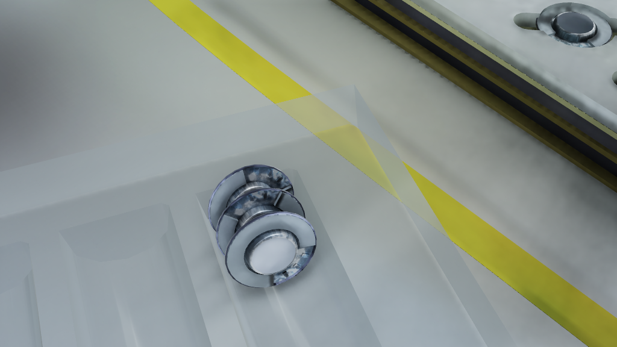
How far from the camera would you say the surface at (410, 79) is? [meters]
About 0.323 m
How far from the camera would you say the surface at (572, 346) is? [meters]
About 0.233 m
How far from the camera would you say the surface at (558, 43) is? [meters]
About 0.291 m
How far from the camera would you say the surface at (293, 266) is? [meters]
About 0.243 m
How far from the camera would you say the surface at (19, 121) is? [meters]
About 0.305 m
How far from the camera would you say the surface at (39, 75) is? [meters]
About 0.326 m
